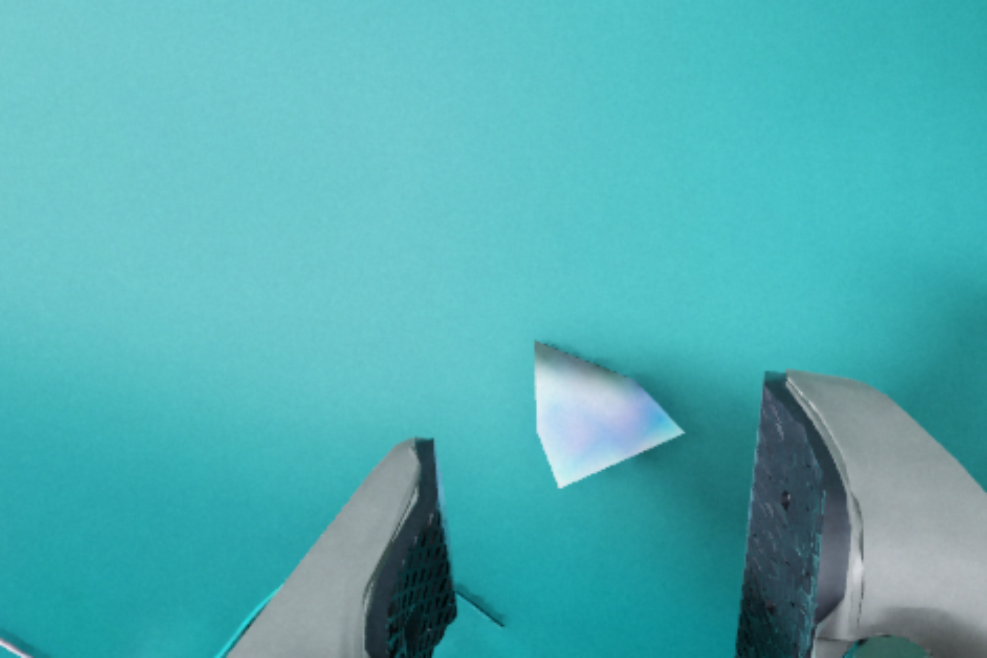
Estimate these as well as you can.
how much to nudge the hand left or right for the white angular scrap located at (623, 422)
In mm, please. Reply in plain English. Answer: 5 mm to the right, roughly.
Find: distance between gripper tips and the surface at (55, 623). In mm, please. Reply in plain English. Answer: The fingertips are 125 mm from the surface at (55, 623).
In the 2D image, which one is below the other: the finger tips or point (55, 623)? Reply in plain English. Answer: In the 2D image, point (55, 623) is below the finger tips.
